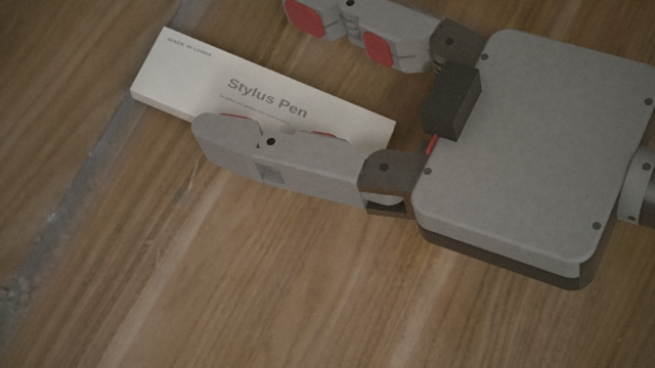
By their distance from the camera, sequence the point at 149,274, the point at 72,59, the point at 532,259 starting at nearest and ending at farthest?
the point at 532,259 → the point at 149,274 → the point at 72,59

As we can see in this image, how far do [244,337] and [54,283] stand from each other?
0.139 meters

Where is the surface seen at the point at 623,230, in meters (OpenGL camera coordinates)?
(0.218, -0.034, -0.807)

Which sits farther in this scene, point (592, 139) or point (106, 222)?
point (106, 222)

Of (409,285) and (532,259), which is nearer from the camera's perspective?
(532,259)

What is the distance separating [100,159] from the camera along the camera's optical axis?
2.632 ft

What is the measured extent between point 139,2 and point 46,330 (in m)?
0.263

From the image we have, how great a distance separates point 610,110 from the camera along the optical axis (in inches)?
25.85

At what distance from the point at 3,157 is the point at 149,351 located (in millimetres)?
181

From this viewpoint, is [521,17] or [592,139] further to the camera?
[521,17]

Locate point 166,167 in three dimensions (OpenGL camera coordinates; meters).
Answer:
(-0.118, 0.012, -0.803)

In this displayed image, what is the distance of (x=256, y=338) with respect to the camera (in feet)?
2.507

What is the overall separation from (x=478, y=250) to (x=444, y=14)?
26.7 cm

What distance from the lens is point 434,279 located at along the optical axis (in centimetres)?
78.6

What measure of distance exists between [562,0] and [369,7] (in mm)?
210

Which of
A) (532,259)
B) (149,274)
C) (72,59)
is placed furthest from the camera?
(72,59)

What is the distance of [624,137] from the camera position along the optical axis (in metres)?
0.646

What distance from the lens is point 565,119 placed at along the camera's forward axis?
66.0cm

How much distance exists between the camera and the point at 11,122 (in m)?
0.808

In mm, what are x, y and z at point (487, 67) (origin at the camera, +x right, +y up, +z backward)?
(101, 73, -689)

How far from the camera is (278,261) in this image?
2.572 ft

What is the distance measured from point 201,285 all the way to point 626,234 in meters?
0.313

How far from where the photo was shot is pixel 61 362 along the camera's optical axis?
751mm
